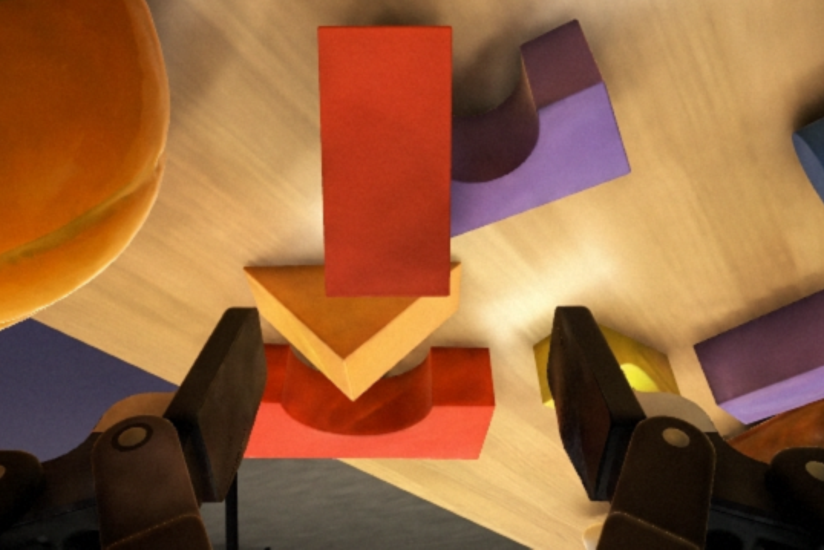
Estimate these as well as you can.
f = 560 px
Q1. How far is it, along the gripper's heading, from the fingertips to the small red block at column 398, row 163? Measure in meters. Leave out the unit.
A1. 0.038

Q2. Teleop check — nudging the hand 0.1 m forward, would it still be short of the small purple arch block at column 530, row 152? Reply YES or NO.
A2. NO

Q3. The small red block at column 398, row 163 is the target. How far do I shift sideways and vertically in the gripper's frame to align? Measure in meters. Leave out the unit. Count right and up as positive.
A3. -0.003, 0.027

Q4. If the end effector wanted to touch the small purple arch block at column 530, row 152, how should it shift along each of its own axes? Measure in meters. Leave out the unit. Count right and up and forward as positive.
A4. 0.038, 0.025, 0.056

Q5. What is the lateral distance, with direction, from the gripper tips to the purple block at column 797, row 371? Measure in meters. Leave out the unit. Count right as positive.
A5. 0.193

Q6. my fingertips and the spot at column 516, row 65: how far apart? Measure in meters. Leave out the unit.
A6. 0.106

